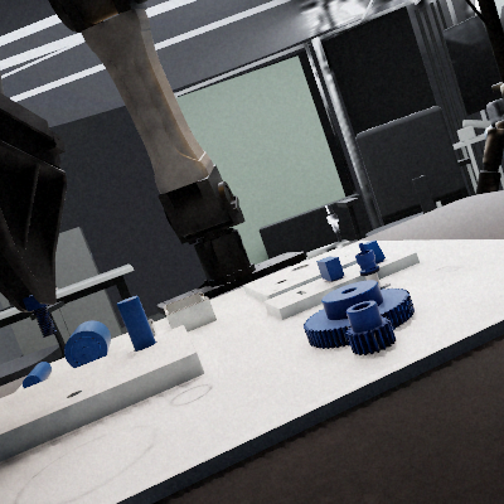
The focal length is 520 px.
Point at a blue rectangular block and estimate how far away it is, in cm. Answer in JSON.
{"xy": [328, 271], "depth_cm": 39.1}
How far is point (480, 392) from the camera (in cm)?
18.6
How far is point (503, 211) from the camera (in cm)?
52.2
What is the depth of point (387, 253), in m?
0.430
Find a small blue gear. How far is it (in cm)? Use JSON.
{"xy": [368, 337], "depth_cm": 24.2}
